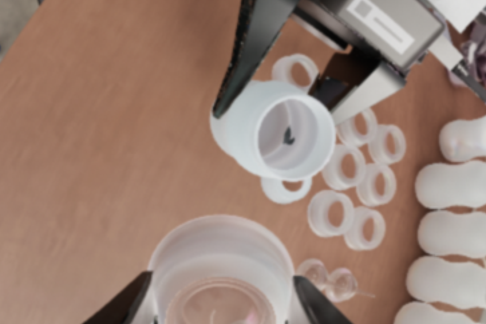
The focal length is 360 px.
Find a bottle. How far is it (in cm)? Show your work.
Location: (237, 137)
Edge pixels: (247, 169), (300, 89)
Size in pixels = sqrt((300 - 247)^2 + (169 - 89)^2) = 96 px
True size: about 4.7 cm
Depth = focal length * true size / size in pixels = 360 * 4.7 / 96 = 17.6 cm
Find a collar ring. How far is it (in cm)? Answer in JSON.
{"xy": [367, 189], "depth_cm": 32.6}
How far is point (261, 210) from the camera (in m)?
0.304
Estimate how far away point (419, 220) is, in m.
0.364
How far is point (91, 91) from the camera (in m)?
0.272
